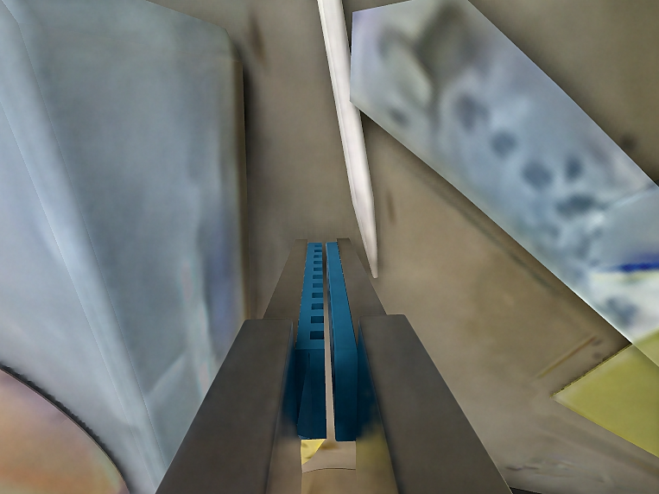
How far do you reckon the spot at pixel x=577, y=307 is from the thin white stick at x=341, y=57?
The distance is about 87 millimetres.

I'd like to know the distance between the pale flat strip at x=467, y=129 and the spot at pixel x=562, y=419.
Straight line: 100 millimetres.

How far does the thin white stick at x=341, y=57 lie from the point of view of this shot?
63 millimetres from the camera.

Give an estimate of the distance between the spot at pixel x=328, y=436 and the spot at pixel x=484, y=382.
My estimate is 73 millimetres.

